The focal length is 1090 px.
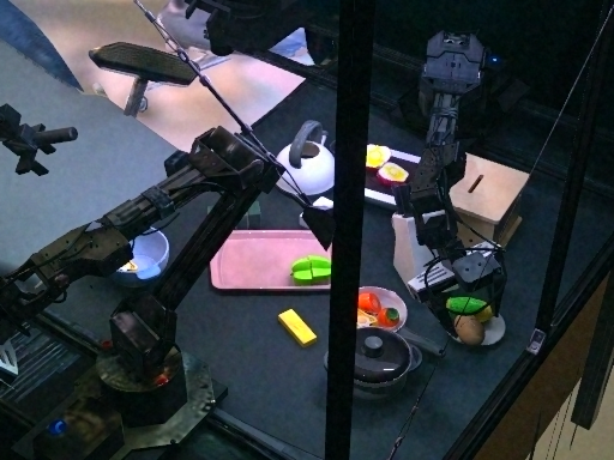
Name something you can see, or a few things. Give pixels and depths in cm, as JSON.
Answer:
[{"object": "cookware", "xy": [389, 389], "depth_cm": 164.5}]

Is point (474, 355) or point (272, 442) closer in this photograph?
point (272, 442)

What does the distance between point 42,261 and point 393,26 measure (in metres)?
1.23

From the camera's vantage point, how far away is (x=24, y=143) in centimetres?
187.0

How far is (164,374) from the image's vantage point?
1.56 m

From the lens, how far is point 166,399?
156.4 cm

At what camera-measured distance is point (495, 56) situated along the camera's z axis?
7.473 feet

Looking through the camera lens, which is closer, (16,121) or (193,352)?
(193,352)

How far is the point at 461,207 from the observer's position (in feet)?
6.08

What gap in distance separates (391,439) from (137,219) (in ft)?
1.70

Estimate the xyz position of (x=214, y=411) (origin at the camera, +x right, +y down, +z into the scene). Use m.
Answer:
(-0.141, 0.276, 1.652)

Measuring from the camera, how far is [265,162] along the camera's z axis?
57.91 inches

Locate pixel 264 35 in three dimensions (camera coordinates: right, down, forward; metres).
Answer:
(-0.095, -0.434, 2.424)

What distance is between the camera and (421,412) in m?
1.66

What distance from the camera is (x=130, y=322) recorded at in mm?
1560

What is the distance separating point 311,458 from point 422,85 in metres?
0.65

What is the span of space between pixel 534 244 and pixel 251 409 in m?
0.62

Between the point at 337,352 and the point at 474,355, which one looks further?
the point at 474,355
